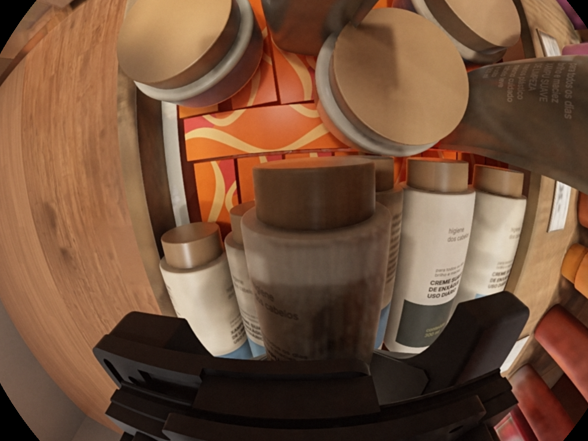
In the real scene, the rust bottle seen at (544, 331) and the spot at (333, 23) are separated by thirty-three centimetres, point to point.
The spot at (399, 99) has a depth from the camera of nine centimetres.
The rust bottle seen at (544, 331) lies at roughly thirteen centimetres from the camera.
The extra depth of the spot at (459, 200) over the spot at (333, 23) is three centimetres.
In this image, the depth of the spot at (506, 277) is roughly thirteen centimetres.
